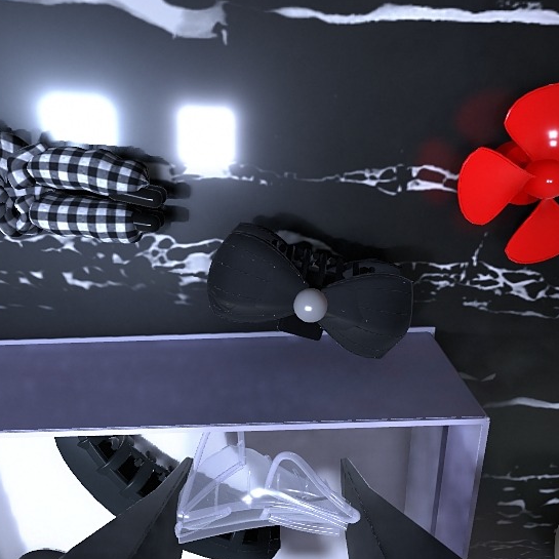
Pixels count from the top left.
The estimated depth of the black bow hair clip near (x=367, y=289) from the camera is 5.7 inches.
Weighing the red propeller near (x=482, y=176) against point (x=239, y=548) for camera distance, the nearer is the red propeller near (x=482, y=176).
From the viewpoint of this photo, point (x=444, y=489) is 6.7 inches away.
